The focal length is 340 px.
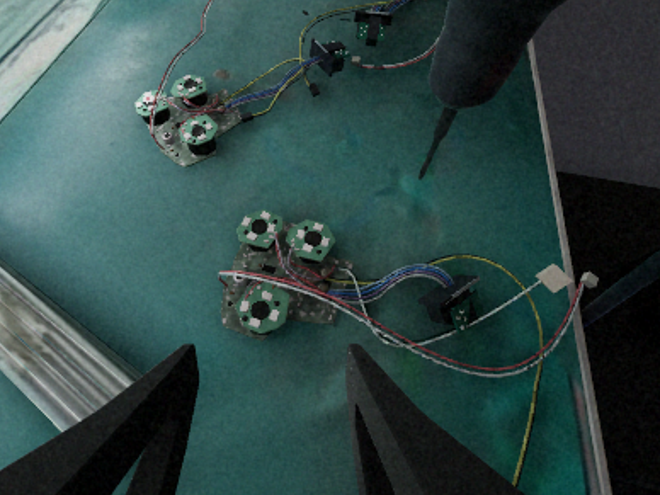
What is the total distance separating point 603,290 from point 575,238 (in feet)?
0.370

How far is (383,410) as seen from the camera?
2.51 inches

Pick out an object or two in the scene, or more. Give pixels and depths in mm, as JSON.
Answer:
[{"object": "aluminium heat sink bar", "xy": [34, 332], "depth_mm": 121}, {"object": "circuit board", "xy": [196, 111], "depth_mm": 182}]

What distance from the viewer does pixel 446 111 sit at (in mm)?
111

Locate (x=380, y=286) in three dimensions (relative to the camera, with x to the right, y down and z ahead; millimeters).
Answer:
(19, 16, 151)

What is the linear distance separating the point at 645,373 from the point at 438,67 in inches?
32.29

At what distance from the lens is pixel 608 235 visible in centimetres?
79.7

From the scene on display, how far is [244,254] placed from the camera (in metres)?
0.153

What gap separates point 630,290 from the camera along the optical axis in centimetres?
13.3

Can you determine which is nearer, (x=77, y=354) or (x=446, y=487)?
(x=446, y=487)

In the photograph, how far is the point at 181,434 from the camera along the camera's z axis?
0.081m

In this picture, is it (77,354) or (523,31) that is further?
(77,354)

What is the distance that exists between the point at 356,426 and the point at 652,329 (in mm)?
816

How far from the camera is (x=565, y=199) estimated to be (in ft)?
2.718

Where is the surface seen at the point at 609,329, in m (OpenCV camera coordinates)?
(0.506, 0.147, 0.706)

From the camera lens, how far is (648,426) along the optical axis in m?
0.641

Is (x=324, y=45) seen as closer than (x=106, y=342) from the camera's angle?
No

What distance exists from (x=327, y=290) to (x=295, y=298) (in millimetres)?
15
